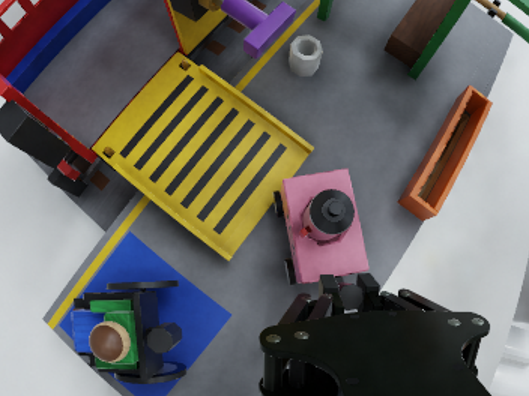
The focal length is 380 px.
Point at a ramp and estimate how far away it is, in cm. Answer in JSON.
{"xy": [188, 170], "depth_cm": 25.3}
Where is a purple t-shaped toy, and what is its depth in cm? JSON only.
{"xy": [247, 17], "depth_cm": 19.7}
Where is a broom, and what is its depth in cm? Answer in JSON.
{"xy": [513, 21], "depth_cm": 30.7}
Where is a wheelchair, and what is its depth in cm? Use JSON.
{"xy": [133, 345], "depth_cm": 17.3}
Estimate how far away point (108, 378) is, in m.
0.226
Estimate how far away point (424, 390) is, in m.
0.087
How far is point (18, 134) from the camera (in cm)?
15.4
